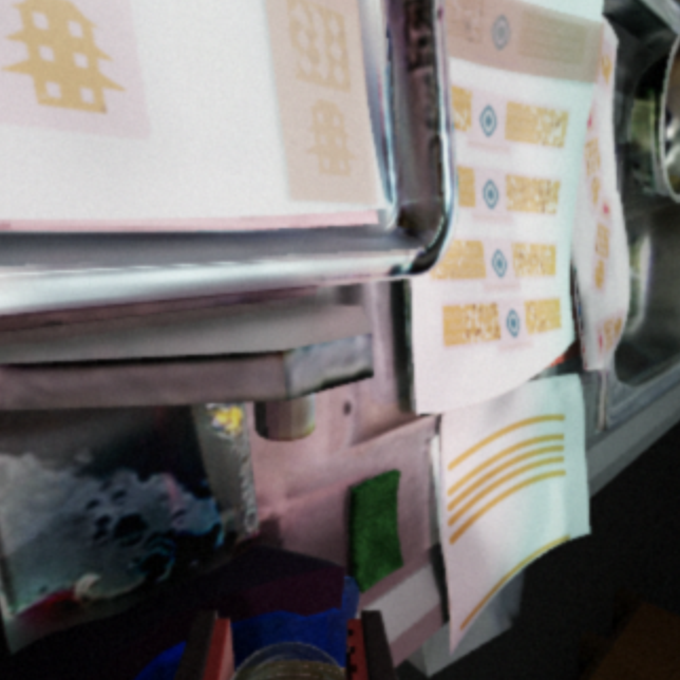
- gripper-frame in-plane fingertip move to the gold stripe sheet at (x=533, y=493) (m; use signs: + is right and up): (0.202, -0.160)
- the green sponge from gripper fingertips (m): 0.199
